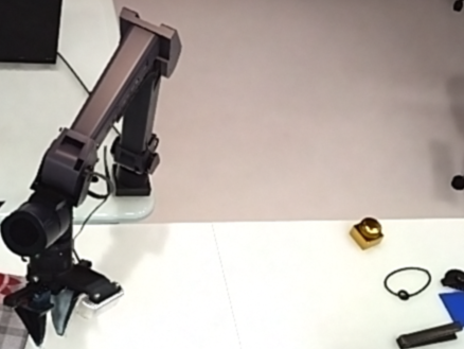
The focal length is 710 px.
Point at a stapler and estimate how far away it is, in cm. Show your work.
Location: (440, 333)
Edge pixels: (397, 344), (462, 328)
Span in the image = √((462 - 397)² + (344 - 328)²) = 67 px
True span ≈ 13.0 cm
Depth = focal length · true span / span in the image = 710 · 13.0 / 67 = 137.8 cm
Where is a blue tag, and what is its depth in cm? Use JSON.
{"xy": [456, 300], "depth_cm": 139.9}
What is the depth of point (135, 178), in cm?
132.5
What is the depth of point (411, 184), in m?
2.75
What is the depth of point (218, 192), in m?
2.47
